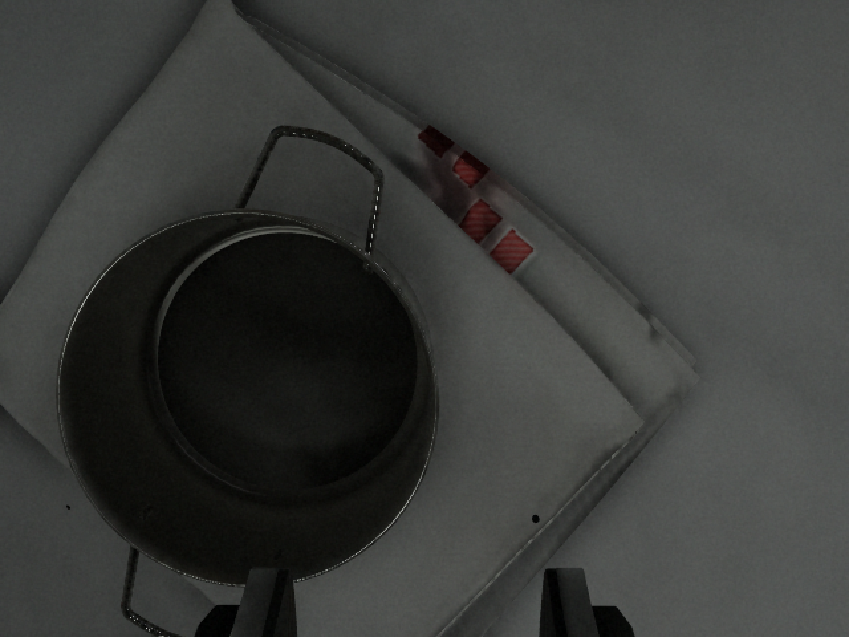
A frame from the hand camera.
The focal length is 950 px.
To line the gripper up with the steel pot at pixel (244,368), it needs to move 5 cm to the left.
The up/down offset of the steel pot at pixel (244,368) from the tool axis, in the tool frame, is 1 cm down.
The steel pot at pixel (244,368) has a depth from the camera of 29 cm.
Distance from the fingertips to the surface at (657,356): 15 cm.
